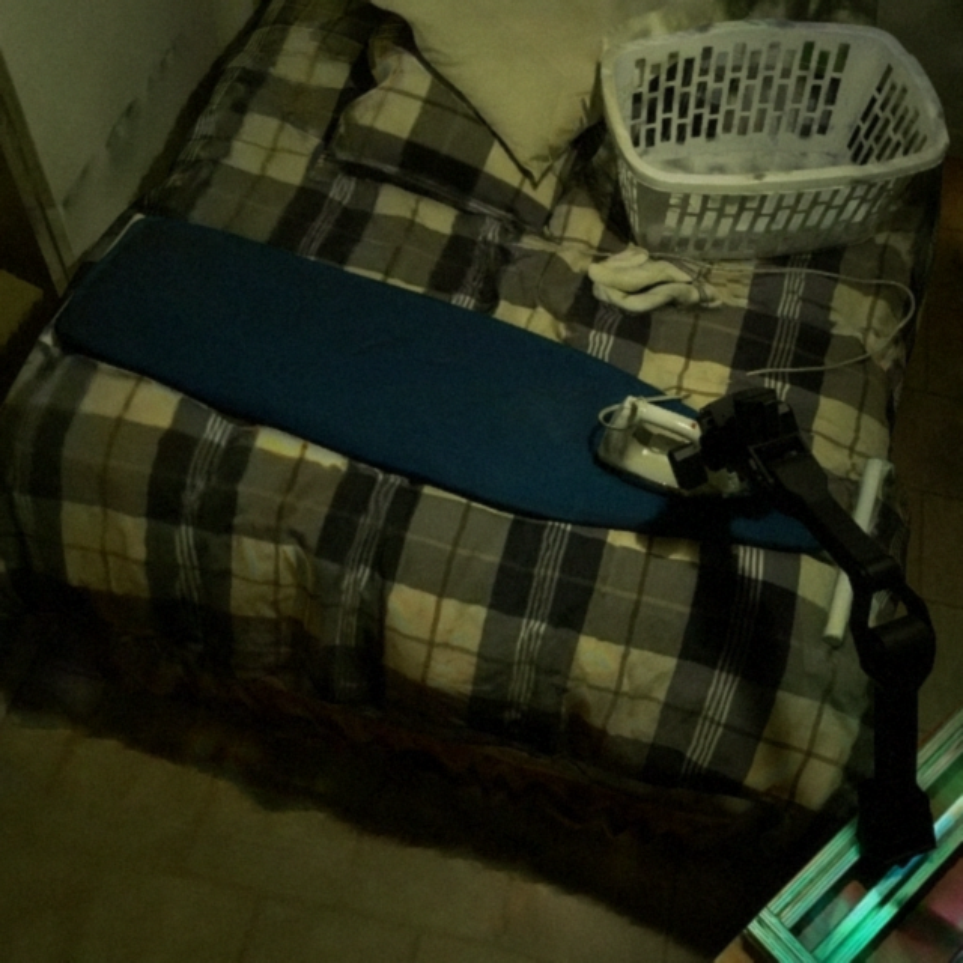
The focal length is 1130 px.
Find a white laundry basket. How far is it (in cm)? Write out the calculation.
Pixel: (772, 185)
Opposite edges: (616, 161), (941, 107)
Span in the image = sqrt((941 - 616)**2 + (161 - 107)**2) = 329 px
True span ~ 60.6 cm
Distance = focal length * true span / span in the image = 1130 * 60.6 / 329 = 208.1 cm
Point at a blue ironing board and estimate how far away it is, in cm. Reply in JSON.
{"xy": [203, 330], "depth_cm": 191.3}
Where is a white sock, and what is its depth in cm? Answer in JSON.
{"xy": [632, 267], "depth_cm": 208.5}
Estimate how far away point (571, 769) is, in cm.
187.0
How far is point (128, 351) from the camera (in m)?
1.881
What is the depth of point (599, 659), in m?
1.722
